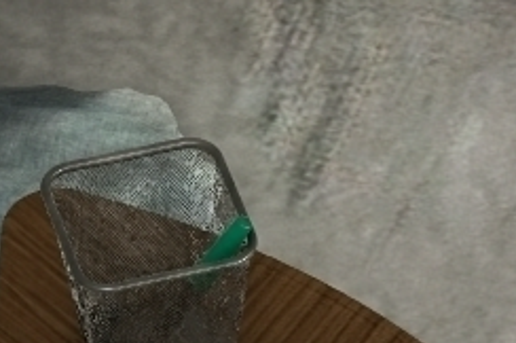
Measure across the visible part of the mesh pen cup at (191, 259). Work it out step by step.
Real span ~ 10.7 cm
Edges: (72, 294), (257, 240)
Apparent span = sqrt((257 - 72)**2 + (294 - 240)**2) = 193 px
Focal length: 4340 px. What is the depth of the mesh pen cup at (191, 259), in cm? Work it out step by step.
Depth = focal length * real span / apparent span = 4340 * 10.7 / 193 = 240.6 cm
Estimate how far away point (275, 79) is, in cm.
321.9
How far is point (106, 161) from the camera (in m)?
2.31
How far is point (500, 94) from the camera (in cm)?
321.6
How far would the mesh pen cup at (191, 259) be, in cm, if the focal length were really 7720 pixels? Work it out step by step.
Depth = focal length * real span / apparent span = 7720 * 10.7 / 193 = 428.0 cm
